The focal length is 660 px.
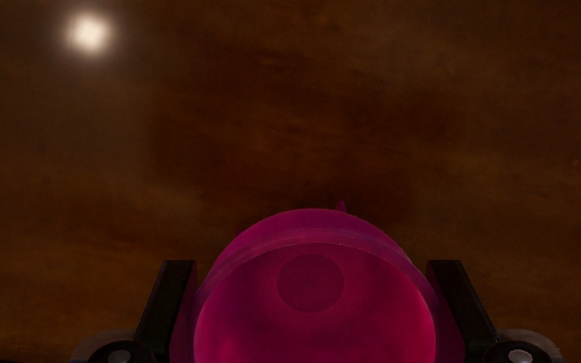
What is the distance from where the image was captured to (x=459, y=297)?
14.0 centimetres

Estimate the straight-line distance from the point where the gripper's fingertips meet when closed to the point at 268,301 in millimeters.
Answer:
18

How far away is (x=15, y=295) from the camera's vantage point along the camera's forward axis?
7.73 inches

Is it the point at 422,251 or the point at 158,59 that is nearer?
the point at 158,59

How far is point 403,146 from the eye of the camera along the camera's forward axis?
0.180m

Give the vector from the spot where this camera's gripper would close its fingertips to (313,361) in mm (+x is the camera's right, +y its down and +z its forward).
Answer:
(1, 23, 14)

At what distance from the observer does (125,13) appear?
0.544 ft

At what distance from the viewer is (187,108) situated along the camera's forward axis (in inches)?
6.90

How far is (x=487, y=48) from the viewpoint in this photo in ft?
0.557

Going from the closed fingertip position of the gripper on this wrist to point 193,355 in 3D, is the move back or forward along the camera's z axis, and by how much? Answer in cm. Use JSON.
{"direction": "back", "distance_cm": 1.8}

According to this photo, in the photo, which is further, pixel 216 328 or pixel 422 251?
pixel 422 251

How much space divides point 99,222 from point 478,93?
4.37 inches

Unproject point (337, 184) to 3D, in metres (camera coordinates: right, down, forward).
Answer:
(0.013, 0.001, 0.184)

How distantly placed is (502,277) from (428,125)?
0.054m

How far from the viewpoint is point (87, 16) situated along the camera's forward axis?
166 millimetres

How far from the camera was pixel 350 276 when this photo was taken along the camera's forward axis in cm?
17.5

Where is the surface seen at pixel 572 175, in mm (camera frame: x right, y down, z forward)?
(79, -2, 183)

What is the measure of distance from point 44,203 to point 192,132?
0.048 m

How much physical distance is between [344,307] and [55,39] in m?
0.104

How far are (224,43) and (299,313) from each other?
0.075 meters

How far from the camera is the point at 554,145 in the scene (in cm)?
18.0

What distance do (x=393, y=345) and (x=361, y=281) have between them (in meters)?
0.018

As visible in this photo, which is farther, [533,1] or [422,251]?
[422,251]

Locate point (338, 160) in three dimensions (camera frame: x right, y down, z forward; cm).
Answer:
(1.3, -0.6, 18.1)

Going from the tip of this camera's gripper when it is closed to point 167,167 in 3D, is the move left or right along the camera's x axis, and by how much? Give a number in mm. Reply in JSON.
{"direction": "left", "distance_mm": 39}
